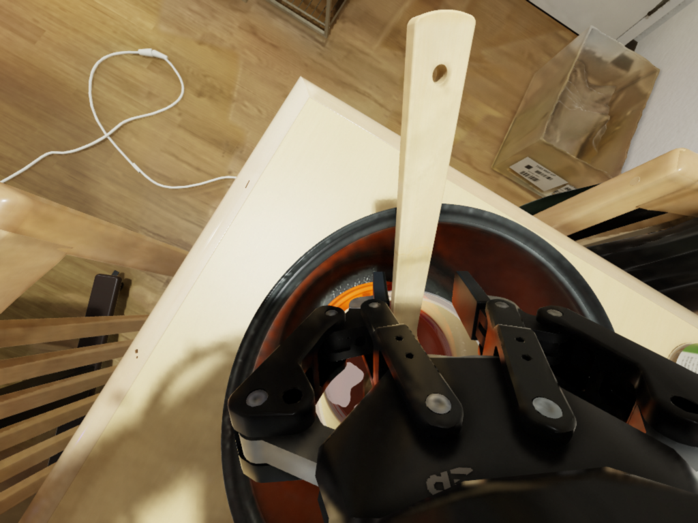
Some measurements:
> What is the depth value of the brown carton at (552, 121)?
1072 millimetres
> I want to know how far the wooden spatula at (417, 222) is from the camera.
159 millimetres
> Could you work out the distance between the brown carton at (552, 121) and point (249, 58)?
1179 millimetres
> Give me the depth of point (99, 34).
1036 millimetres
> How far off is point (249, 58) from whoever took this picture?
1113 millimetres
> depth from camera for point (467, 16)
111 millimetres
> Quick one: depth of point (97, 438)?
255 millimetres
